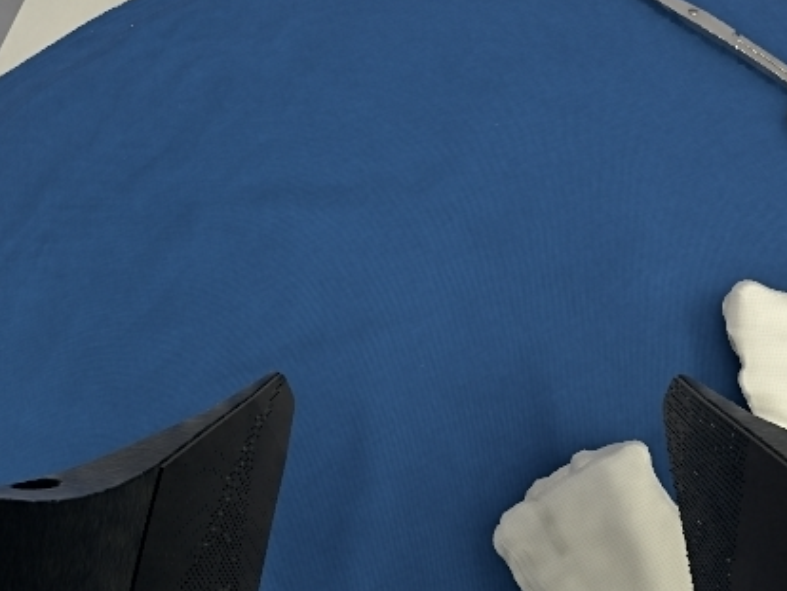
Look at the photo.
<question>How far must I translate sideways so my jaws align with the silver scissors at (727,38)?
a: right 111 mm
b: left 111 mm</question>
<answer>a</answer>
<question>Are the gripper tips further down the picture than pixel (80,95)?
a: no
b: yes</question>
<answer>b</answer>
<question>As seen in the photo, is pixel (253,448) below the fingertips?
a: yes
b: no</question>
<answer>a</answer>
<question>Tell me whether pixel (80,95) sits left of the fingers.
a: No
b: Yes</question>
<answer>b</answer>
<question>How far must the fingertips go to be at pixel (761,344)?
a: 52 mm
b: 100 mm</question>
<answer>b</answer>
